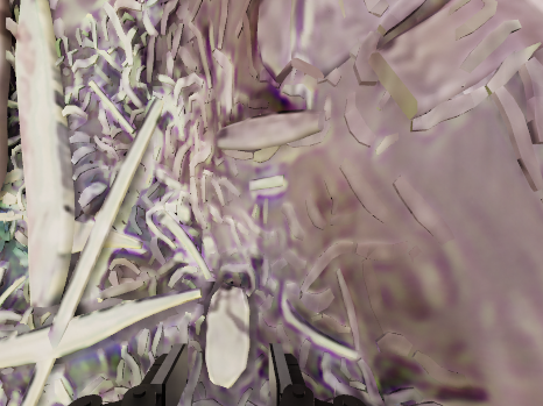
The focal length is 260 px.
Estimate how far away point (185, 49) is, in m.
0.172
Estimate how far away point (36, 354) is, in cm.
16.8
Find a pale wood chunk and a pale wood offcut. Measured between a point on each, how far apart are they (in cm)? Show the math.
Pale wood chunk: pixel (225, 358), depth ≈ 16.5 cm
Pale wood offcut: pixel (44, 99), depth ≈ 18.2 cm
Offset in the image plane ≈ 21.7 cm
Depth offset = 18.2 - 16.5 = 1.7 cm
Total distance = sqrt(offset in the image plane^2 + depth offset^2) = sqrt(21.7^2 + 1.7^2) = 21.8 cm
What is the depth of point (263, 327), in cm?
17.6
